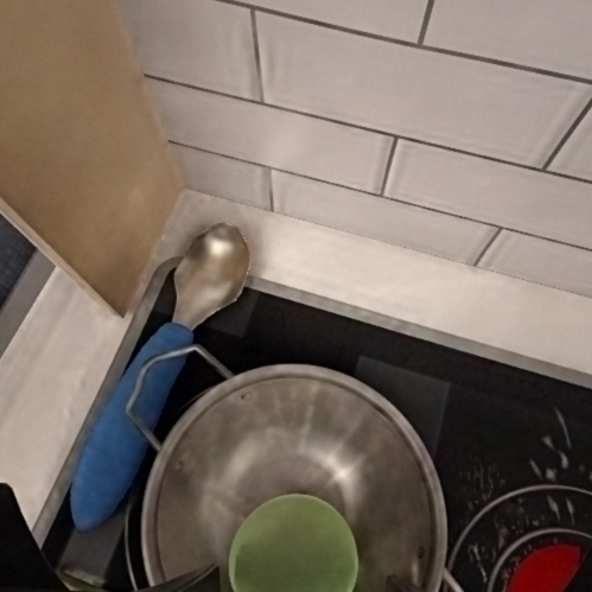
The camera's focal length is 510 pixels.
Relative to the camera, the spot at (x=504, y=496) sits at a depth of 0.195m.
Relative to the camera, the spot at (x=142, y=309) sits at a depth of 0.225m.
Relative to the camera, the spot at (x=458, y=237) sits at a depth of 0.219m.
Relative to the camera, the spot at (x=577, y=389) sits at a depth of 0.210m.
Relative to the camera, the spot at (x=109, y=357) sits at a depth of 0.221m.
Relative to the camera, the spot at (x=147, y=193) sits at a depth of 0.216m.
